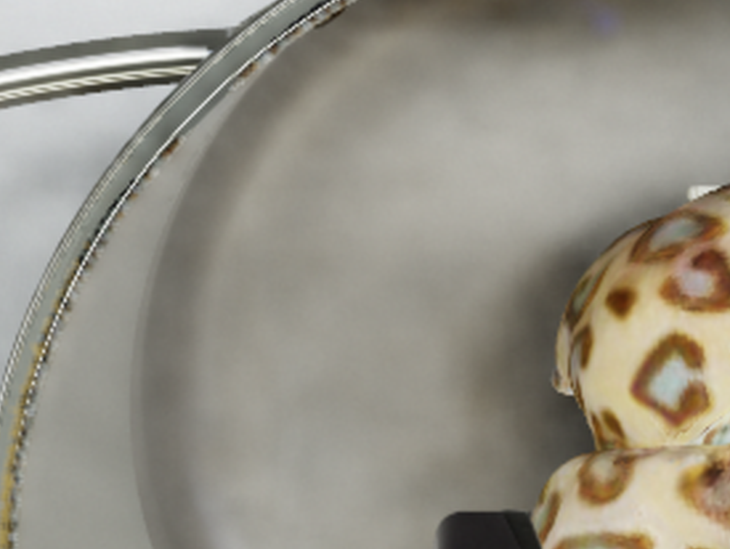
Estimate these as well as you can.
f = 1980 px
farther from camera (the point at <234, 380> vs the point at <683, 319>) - the point at <234, 380>
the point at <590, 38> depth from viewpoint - 22.2 centimetres
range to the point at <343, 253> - 23.0 centimetres
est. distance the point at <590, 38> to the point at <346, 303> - 4.2 centimetres
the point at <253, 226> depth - 22.9 centimetres
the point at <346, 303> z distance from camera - 23.2 centimetres
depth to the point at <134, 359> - 22.0 centimetres
